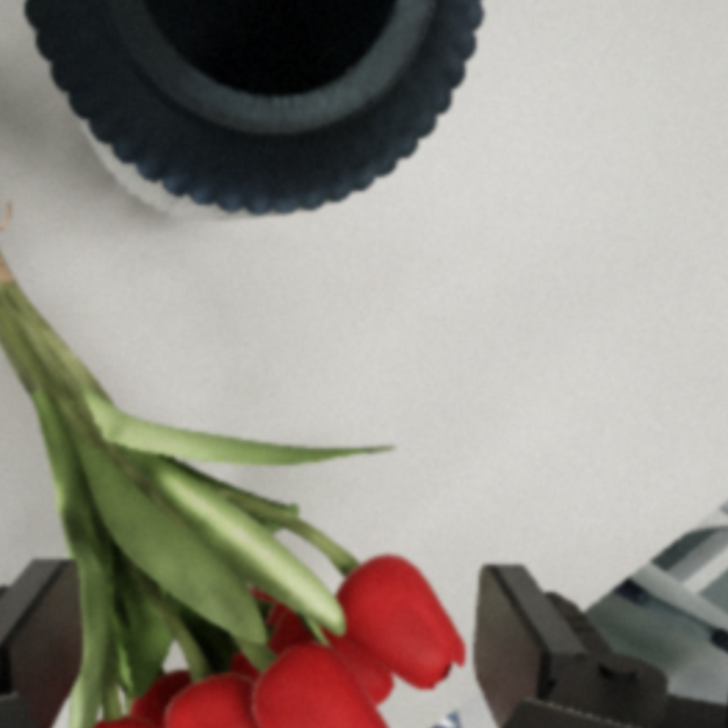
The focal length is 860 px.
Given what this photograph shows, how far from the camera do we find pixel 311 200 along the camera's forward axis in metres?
0.192

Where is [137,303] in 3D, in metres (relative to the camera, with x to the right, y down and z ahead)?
(-0.096, -0.025, 0.364)

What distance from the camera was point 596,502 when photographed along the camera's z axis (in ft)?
1.416

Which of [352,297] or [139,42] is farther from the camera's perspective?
[352,297]

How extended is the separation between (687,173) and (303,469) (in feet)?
0.719

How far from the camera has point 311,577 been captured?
0.839 feet

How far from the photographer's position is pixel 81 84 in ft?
0.580

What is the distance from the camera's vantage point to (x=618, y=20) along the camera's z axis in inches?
15.63

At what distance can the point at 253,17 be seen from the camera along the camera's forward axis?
14.02 inches

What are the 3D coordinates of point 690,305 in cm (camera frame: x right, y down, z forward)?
(15.3, -2.5, 42.7)

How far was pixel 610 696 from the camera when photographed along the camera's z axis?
3.97 inches

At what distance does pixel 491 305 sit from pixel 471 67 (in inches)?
3.89

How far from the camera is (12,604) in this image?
12.1cm

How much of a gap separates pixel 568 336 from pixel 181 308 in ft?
0.586

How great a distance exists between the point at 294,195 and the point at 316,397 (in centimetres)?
20.5
